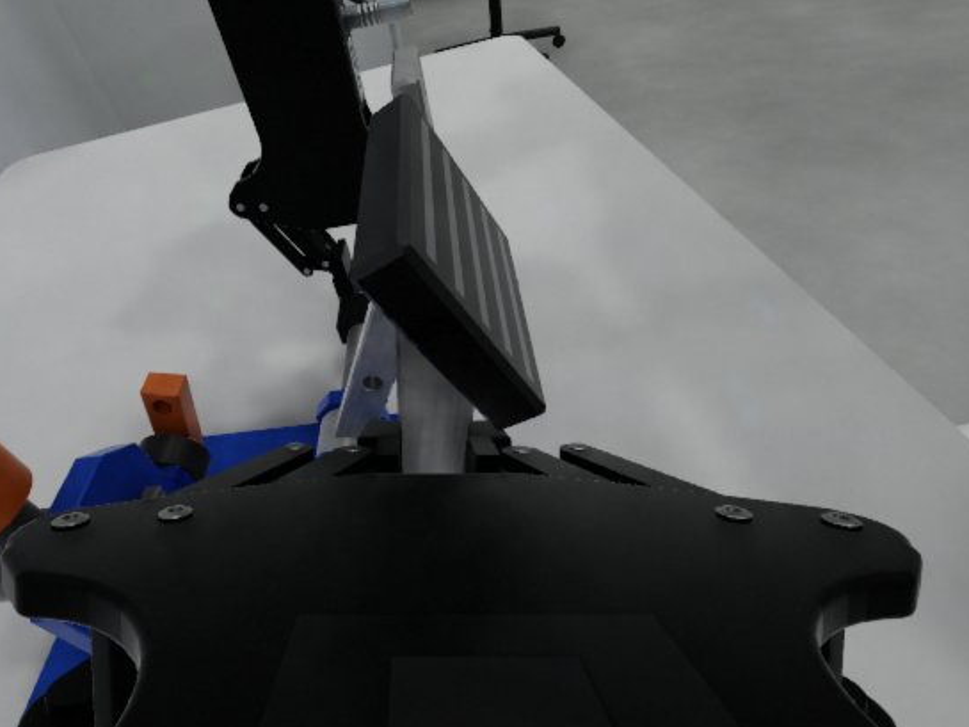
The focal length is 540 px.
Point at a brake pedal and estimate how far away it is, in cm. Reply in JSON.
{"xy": [470, 363], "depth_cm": 6.6}
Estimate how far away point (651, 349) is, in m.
0.254
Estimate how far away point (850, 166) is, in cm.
153.7
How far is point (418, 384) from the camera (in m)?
0.093
